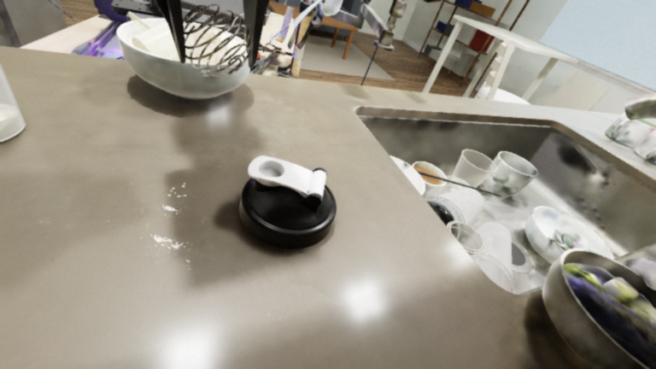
Query: Does the gap between the lens and the black shaker lid seen at 289,207 exceed 20 inches? Write 1 for yes and 0 for no.
Result: 0
Query: What's the distance from my viewpoint to the translucent cup seen at 471,168? Report lengths in inches. Answer in a sentence.
Result: The camera is 27.6 inches from the translucent cup seen at 471,168.
Query: How much is the distance from the translucent cup seen at 471,168 to the spot at 325,279? Report lengths in inches. Tell me briefly.
Result: Best guess: 23.4 inches.
Query: The black shaker lid seen at 289,207 is how far from the wire whisk ball seen at 190,12? Report lengths in inches. Tell me briefly.
Result: roughly 6.5 inches
Query: Let me know how far beyond the spot at 220,314 the spot at 554,351 sits along the viewing direction. Report lengths in inches. Tell me briefly.
Result: Close to 1.9 inches.
Query: How big is the depth gap between the spot at 219,86 and the wire whisk ball seen at 190,12? Report lengths in inches. Tell me briefly.
Result: 6.6 inches farther.
Query: I want the one farther from the camera, the spot at 208,21 or the spot at 325,279. Answer in a sentence.
Result: The spot at 325,279 is more distant.
